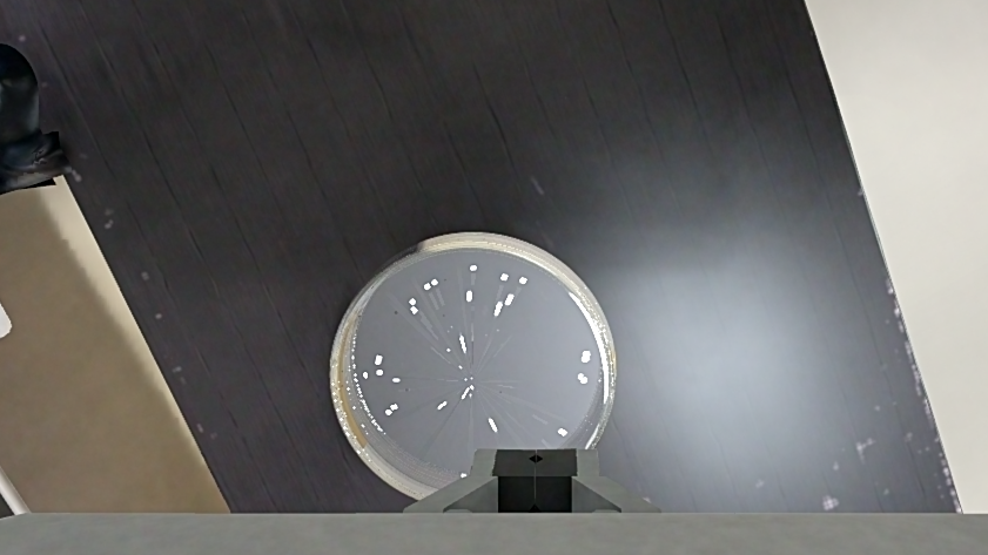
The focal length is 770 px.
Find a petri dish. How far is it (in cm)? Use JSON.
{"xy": [418, 359], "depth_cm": 25.1}
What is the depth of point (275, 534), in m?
0.128
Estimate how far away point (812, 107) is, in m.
0.256
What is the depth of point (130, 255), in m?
0.265
